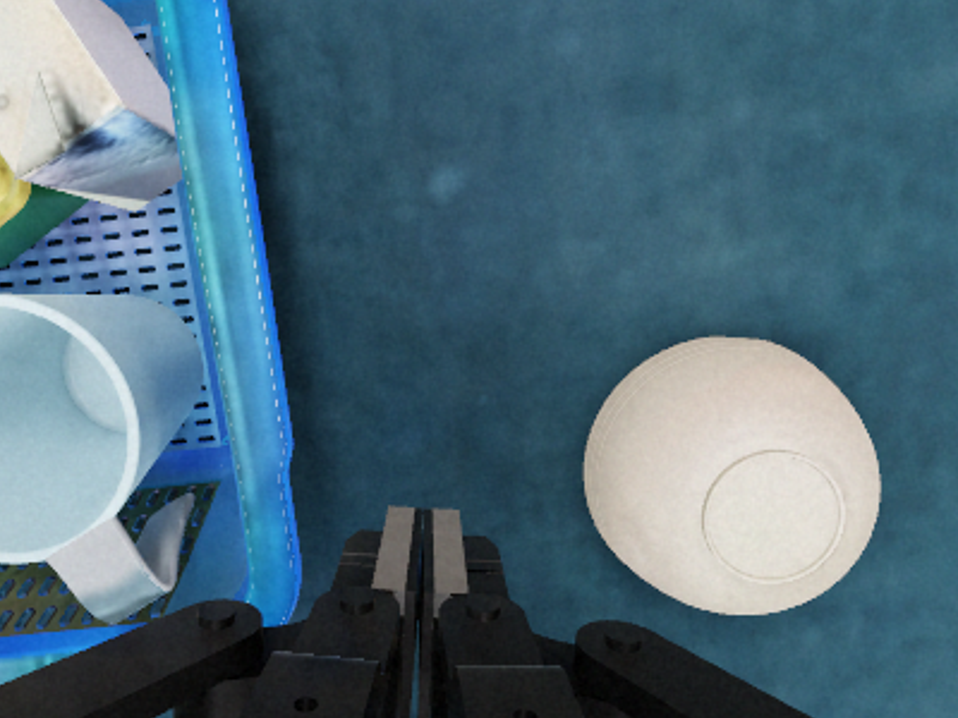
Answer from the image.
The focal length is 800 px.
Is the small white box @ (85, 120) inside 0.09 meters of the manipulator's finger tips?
no

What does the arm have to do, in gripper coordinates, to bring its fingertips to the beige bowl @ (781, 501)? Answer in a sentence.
In the gripper's own frame, the offset from the fingertips to the beige bowl @ (781, 501) is 0.125 meters right, 0.036 meters down and 0.133 meters forward.

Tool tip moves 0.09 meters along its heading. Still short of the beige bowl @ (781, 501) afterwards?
yes

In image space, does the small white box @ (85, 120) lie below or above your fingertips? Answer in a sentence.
In the picture, the small white box @ (85, 120) is above the fingertips.

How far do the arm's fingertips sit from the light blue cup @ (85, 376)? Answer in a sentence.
Right now, the light blue cup @ (85, 376) is 0.233 meters from the gripper tips.

